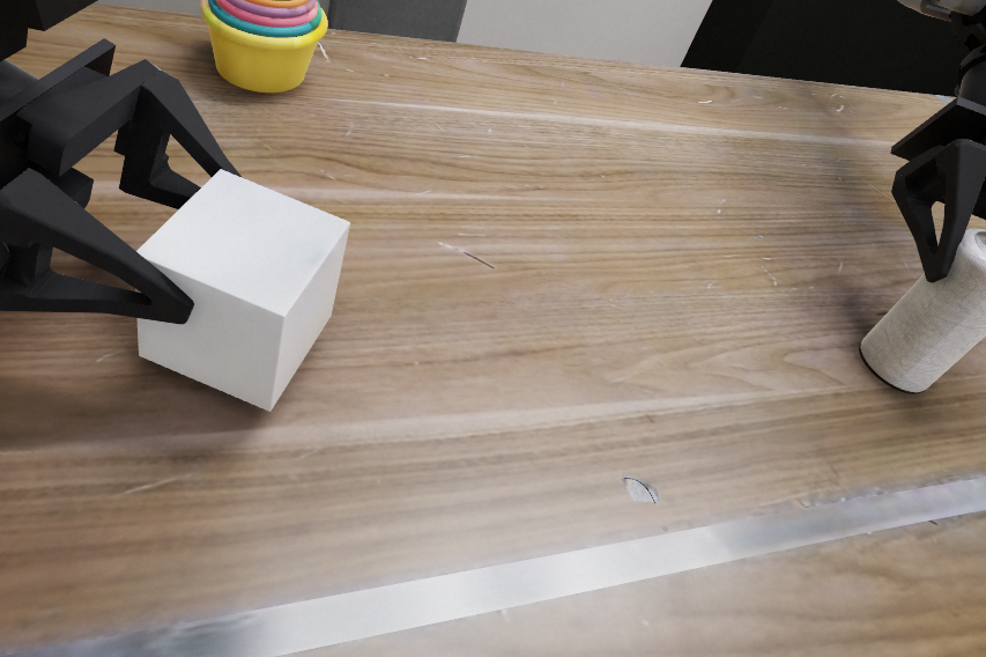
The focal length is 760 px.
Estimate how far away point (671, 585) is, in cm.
34.1
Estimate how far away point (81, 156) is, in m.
0.317
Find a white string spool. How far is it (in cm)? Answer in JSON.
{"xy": [961, 322], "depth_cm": 43.6}
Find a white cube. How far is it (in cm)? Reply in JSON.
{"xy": [245, 334], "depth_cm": 30.9}
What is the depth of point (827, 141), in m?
0.720
